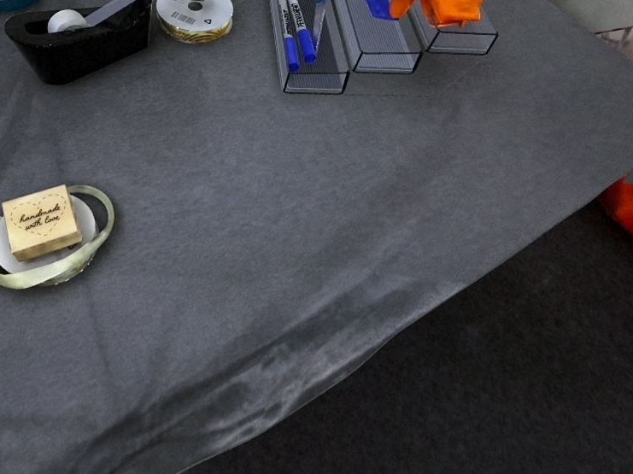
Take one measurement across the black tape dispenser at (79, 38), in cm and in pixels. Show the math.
Real span ≈ 14.8 cm
Edge pixels: (20, 54), (151, 19)
Apparent span = √((151 - 20)² + (54 - 19)²) = 136 px
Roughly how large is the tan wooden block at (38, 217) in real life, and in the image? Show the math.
Real span ≈ 5.3 cm
Edge pixels: (31, 193), (49, 252)
Apparent span = √((49 - 31)² + (252 - 193)²) = 62 px
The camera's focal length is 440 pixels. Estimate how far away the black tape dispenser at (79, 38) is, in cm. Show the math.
Depth = focal length · real span / apparent span = 440 · 14.8 / 136 = 47.9 cm
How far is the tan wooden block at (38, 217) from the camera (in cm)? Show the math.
Depth = focal length · real span / apparent span = 440 · 5.3 / 62 = 37.6 cm
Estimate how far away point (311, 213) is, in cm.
44.9
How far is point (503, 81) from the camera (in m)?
0.598
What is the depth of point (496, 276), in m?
1.240
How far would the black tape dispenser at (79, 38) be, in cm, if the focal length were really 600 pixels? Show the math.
Depth = focal length · real span / apparent span = 600 · 14.8 / 136 = 65.3 cm
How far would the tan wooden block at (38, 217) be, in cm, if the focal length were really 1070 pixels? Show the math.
Depth = focal length · real span / apparent span = 1070 · 5.3 / 62 = 91.5 cm
